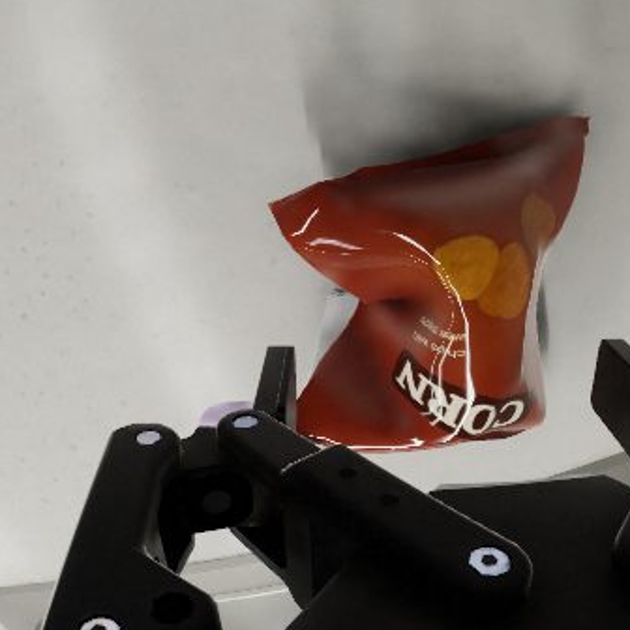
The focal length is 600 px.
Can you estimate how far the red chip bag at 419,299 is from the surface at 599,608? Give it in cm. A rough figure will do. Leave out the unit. 16
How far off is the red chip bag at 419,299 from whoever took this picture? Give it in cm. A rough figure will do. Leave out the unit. 22
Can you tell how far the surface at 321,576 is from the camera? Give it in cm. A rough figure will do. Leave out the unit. 10
